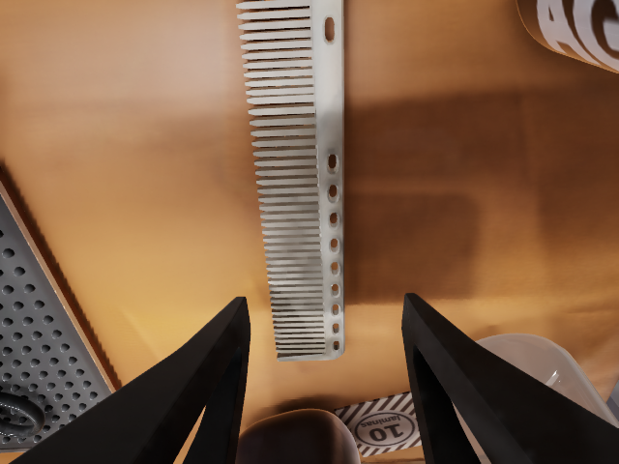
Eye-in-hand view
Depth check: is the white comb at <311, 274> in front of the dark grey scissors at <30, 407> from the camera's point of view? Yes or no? Yes.
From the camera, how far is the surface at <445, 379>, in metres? I'd say 0.082 m.
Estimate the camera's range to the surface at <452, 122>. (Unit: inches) It's 4.6 in away.
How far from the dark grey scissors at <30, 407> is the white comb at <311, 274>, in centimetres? Roughly 14.2 cm.
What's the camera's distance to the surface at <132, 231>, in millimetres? I'd estimate 137 mm.
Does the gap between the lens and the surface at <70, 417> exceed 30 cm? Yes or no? No.
